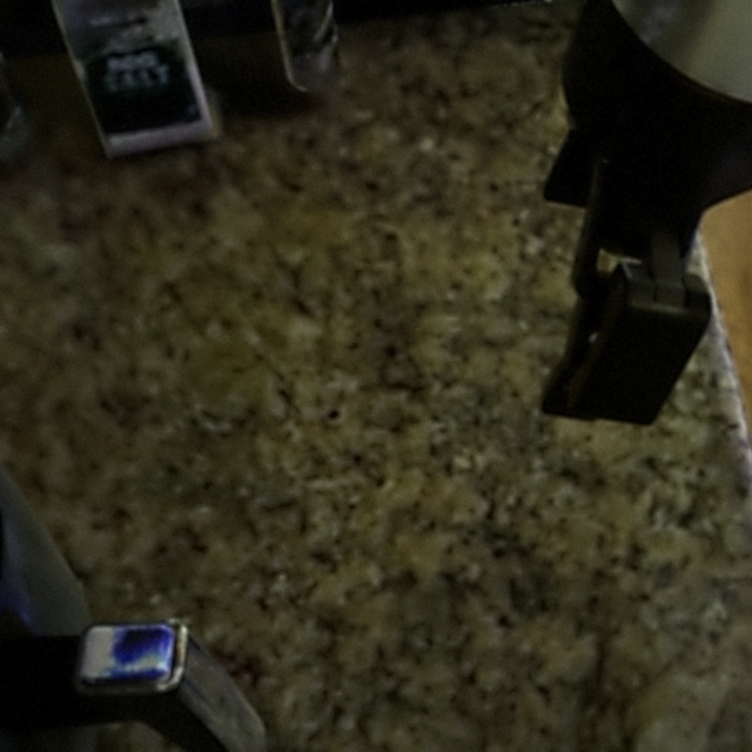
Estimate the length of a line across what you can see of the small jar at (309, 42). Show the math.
Real span ≈ 3.3 cm
Edges: (280, 48), (337, 37)
Span in the image = √((337 − 280)² + (48 − 37)²) = 58 px
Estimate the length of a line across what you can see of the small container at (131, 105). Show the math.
Real span ≈ 6.3 cm
Edges: (79, 81), (191, 48)
Span in the image = √((191 − 79)² + (81 − 48)²) = 117 px
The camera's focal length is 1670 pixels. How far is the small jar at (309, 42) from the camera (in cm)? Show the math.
Depth = focal length × real span / span in the image = 1670 × 3.3 / 58 = 95.0 cm
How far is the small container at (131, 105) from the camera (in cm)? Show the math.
Depth = focal length × real span / span in the image = 1670 × 6.3 / 117 = 89.9 cm
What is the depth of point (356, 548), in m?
0.842
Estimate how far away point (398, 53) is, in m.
1.018
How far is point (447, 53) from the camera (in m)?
1.019
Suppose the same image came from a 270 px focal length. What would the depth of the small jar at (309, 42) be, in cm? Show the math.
Depth = focal length × real span / span in the image = 270 × 3.3 / 58 = 15.4 cm
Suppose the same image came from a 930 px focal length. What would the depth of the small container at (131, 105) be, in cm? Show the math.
Depth = focal length × real span / span in the image = 930 × 6.3 / 117 = 50.1 cm
